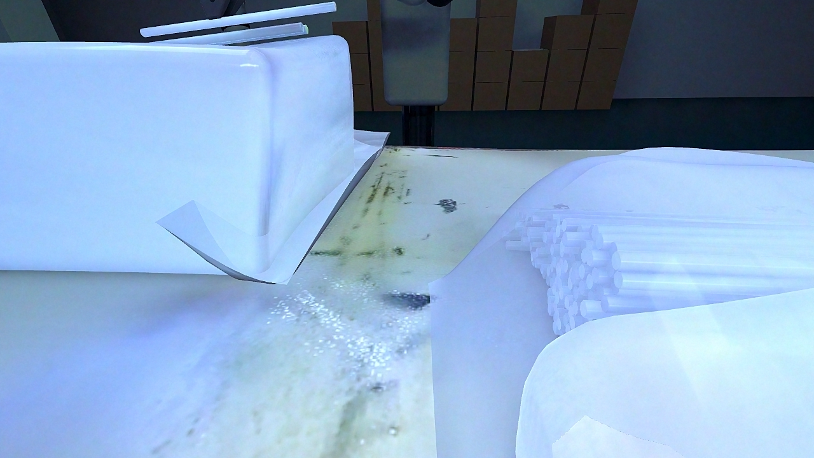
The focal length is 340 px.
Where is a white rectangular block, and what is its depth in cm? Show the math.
Location: (266, 147)
Endpoints: (190, 44), (190, 273)
Size in pixels = 273 − 44 = 229 px
True size ≈ 15.2 cm
Distance = focal length × true size ÷ size in pixels = 340 × 15.2 ÷ 229 = 22.6 cm
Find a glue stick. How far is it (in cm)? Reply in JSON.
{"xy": [324, 7], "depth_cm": 32.3}
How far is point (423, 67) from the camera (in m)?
0.864
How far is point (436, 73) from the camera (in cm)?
86.8
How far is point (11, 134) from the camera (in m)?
0.211
